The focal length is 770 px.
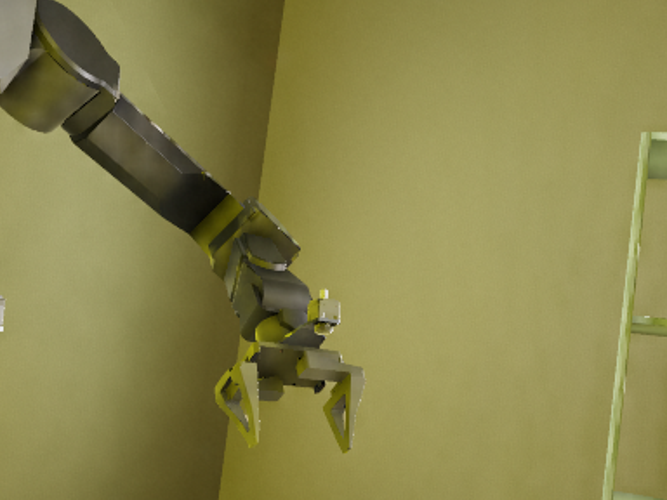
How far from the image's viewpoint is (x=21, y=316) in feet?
6.962

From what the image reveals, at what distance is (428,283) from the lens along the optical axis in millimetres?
2703

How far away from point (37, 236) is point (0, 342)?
30.8 centimetres

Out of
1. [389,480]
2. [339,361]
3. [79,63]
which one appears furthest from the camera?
[389,480]

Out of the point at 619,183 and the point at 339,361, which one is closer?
the point at 339,361

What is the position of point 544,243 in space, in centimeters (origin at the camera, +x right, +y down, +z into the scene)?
(69.7, -1.7, 253.8)

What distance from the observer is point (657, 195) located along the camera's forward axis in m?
2.402

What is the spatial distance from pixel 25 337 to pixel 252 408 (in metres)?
1.605

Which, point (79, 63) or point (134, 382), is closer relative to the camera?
point (79, 63)

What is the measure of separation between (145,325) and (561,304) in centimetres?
136.8

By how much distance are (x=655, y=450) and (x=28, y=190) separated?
196.2 centimetres

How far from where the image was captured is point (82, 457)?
2.328 metres

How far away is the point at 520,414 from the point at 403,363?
1.456 feet

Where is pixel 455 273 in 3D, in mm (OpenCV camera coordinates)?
(425, 85, 2662)

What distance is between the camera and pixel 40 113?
36.48 inches

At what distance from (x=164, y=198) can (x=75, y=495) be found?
1606mm

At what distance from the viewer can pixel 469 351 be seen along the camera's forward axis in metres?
2.589

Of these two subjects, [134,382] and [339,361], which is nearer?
[339,361]

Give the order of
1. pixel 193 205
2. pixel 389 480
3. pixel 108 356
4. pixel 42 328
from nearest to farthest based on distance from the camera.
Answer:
pixel 193 205
pixel 42 328
pixel 108 356
pixel 389 480

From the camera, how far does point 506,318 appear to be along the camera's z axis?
2551 mm

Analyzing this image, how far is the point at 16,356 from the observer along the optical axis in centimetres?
210.9

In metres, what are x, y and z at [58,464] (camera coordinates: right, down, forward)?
(-0.813, 0.636, 2.246)

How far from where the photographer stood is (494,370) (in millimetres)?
2538
